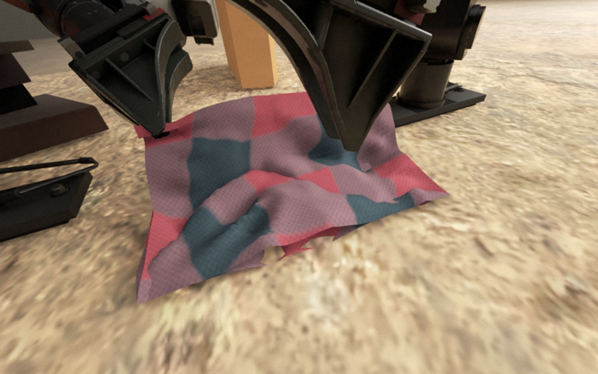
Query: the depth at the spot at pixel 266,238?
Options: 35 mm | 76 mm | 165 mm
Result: 165 mm
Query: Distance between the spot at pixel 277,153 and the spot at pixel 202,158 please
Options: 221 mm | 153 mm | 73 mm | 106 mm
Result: 73 mm
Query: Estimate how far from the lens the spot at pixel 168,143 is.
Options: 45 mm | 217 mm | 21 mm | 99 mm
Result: 217 mm
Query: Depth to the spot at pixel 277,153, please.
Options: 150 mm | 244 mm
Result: 244 mm
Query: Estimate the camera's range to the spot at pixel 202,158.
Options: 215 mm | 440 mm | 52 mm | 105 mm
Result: 215 mm
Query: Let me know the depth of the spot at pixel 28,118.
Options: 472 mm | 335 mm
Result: 335 mm
